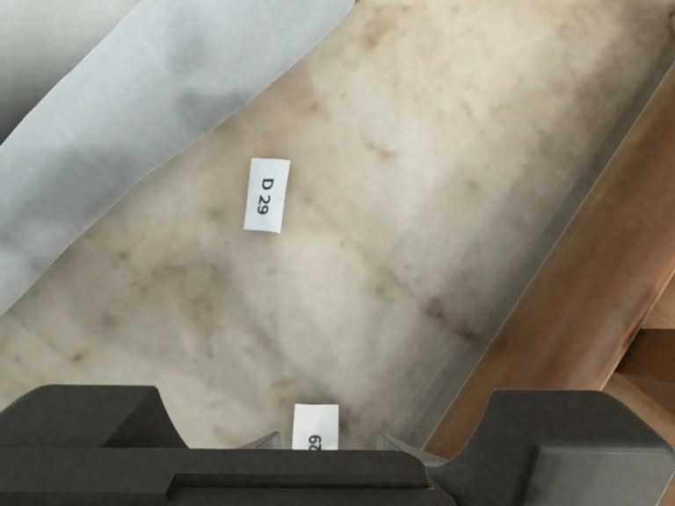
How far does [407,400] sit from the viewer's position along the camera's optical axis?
0.524 feet

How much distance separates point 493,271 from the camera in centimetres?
16.4

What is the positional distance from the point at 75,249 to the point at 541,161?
247 millimetres

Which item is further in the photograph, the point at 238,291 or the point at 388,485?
the point at 238,291

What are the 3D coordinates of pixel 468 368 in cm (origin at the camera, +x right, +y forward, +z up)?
(6.9, 16.2, -6.1)

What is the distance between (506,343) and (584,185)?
0.336 ft

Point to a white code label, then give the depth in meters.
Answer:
(259, 198), 0.155 meters

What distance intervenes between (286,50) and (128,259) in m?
0.123

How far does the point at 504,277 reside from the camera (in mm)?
164

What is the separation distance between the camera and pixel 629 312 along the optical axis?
11.9 cm

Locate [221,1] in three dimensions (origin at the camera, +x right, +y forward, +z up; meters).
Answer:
(-0.040, 0.106, 0.087)

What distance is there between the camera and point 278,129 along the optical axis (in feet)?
0.524

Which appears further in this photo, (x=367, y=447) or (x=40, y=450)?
(x=367, y=447)

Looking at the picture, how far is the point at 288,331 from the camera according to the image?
0.516 feet

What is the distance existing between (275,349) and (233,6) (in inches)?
5.67

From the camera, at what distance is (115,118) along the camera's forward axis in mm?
111

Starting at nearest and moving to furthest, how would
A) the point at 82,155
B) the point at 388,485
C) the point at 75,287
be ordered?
the point at 388,485 < the point at 82,155 < the point at 75,287

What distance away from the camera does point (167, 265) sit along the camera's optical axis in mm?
155
